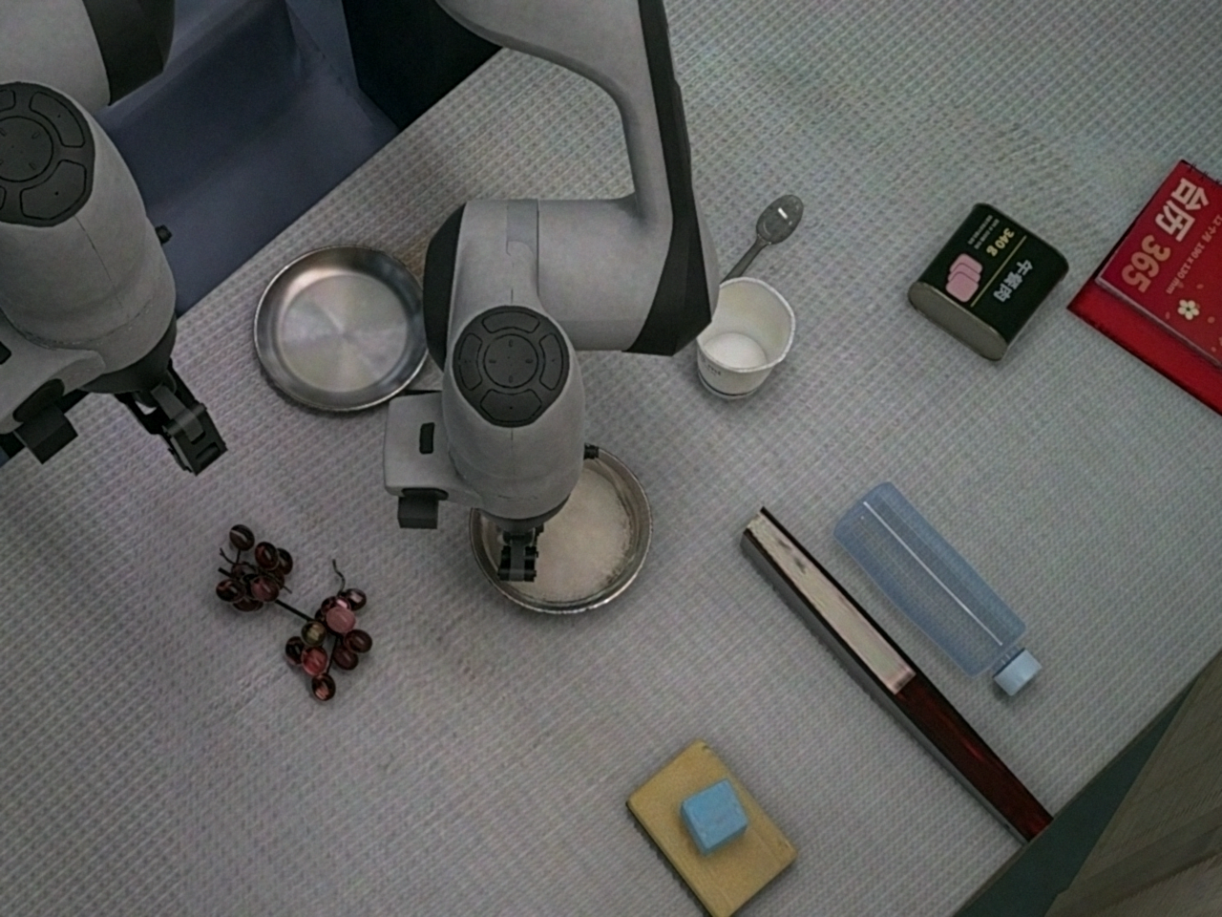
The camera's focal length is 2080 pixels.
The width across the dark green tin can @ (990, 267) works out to 0.09 m.
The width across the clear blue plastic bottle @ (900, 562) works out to 0.06 m.
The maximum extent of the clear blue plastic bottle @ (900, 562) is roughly 0.16 m.
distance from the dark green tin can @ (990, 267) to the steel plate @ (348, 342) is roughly 0.50 m
